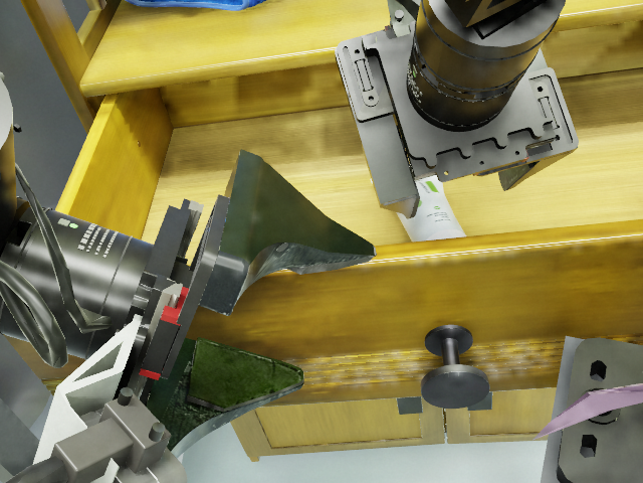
- Is the spot at pixel (609, 181) out past 0.3 metres from the camera? Reply YES or NO.
- YES
- The spot at pixel (180, 309) is how far from the camera?
- around 0.251 metres
- closer one? the spot at pixel (449, 127) / the spot at pixel (70, 333)
- the spot at pixel (70, 333)
